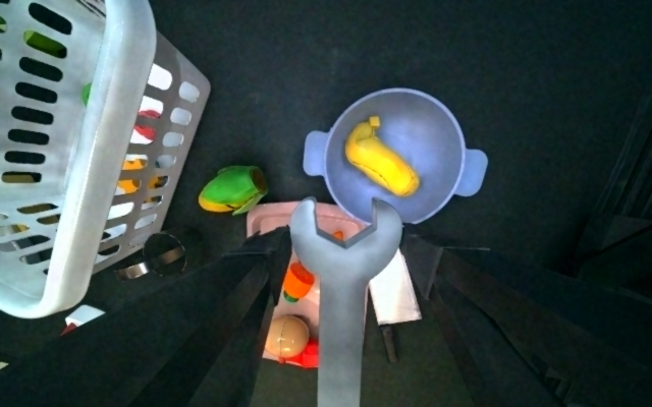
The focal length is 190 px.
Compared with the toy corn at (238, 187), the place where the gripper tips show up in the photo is lower.
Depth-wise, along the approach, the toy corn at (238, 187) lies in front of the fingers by 0.106 m.
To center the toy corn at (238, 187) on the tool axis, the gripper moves 0.096 m left and 0.030 m down.
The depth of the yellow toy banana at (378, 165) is 0.177 m.
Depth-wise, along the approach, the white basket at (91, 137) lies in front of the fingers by 0.058 m.
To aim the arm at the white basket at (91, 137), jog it 0.158 m left and 0.029 m up.
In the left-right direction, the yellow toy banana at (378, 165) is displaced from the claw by 0.040 m right.
